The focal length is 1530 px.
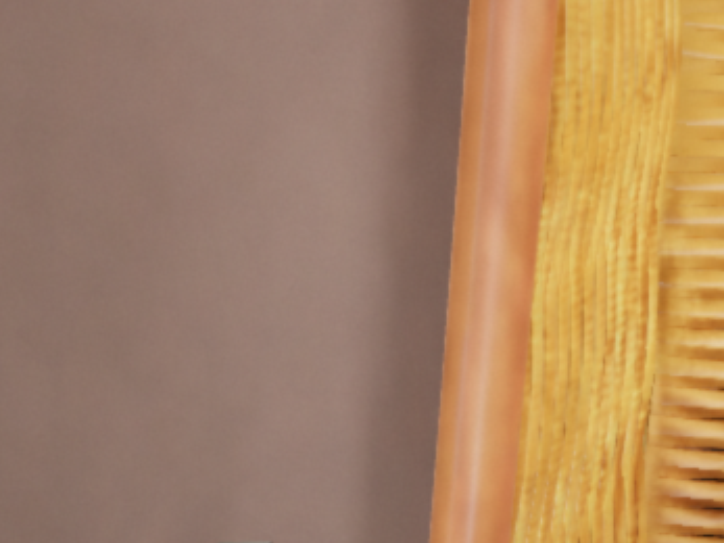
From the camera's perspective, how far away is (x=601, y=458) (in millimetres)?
246

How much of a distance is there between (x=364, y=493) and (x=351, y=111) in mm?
73

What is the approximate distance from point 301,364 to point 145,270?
0.034 m

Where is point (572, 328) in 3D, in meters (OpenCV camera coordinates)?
(0.031, 0.009, 0.227)

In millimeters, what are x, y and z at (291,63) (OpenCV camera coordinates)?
(-12, -36, 269)

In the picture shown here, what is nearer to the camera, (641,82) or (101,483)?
(641,82)

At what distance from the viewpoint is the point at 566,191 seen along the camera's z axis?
0.215 m

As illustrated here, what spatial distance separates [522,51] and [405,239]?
9.1 cm

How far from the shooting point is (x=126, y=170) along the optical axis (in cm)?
28.1

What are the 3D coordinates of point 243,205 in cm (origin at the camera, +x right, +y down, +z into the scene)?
(-2.1, -1.2, 27.8)

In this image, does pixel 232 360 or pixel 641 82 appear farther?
pixel 232 360

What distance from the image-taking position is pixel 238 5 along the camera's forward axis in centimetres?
26.8

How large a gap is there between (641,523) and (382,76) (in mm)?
90

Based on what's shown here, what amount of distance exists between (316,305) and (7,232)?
0.196 ft

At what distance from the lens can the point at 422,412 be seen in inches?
11.12

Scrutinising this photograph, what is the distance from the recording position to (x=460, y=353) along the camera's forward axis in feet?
0.650

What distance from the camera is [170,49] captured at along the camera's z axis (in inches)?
10.75

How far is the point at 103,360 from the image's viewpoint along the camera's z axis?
0.958ft

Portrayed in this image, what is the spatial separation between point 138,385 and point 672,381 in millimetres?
101

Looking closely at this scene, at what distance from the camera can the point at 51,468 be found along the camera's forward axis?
0.986 feet
